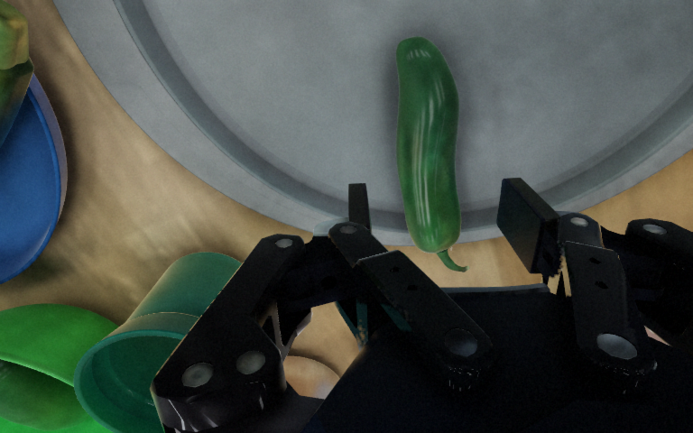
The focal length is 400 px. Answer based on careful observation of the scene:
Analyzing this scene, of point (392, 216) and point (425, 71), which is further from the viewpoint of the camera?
point (392, 216)

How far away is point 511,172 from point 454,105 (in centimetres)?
6.5

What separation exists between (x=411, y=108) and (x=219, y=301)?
12.7 cm

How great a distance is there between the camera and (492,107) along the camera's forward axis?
0.674 feet

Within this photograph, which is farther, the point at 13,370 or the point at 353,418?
the point at 13,370

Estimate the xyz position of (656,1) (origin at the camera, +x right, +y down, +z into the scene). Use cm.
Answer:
(14.4, -10.0, 18.5)

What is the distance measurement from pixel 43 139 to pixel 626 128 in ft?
1.003

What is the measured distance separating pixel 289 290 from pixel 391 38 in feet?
0.441

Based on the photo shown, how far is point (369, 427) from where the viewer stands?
2.55 inches

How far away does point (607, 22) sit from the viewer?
0.619 ft

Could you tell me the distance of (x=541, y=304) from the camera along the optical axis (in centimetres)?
9.0

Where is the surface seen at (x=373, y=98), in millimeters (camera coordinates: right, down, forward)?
(13, -60, 202)

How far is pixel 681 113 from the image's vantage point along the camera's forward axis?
204 millimetres

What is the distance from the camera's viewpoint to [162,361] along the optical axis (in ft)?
0.753

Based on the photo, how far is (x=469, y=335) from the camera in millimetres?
73

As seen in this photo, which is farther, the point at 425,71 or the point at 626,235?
the point at 425,71

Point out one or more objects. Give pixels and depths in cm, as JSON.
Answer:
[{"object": "small green chili pepper", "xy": [425, 105], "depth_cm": 17.7}]

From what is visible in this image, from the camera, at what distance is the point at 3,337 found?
0.195m
